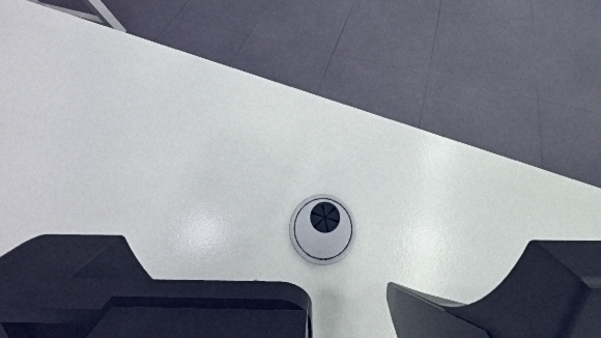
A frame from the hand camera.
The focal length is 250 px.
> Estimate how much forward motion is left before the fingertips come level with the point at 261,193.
About 9.6 cm
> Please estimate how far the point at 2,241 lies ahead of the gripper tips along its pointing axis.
About 6.5 cm
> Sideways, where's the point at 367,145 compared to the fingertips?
Right 4.5 cm
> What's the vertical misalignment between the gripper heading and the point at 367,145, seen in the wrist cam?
Up 4.1 cm
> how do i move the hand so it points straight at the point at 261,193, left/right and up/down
Left 5.9 cm; up 0.4 cm
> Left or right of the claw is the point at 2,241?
Left
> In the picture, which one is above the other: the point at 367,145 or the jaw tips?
The point at 367,145
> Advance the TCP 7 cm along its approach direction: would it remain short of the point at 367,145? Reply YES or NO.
YES
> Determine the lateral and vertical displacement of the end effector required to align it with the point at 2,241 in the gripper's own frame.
Left 29.1 cm; down 3.1 cm
